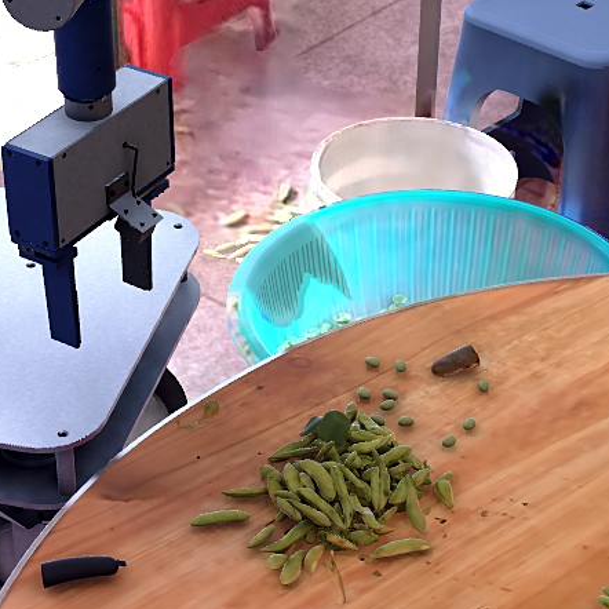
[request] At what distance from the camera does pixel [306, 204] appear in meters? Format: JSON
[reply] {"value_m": 3.24}
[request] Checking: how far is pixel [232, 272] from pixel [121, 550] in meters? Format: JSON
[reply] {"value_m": 1.65}
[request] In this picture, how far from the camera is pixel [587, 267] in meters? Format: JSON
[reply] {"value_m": 2.05}
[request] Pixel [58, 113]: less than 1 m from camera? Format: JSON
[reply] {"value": false}
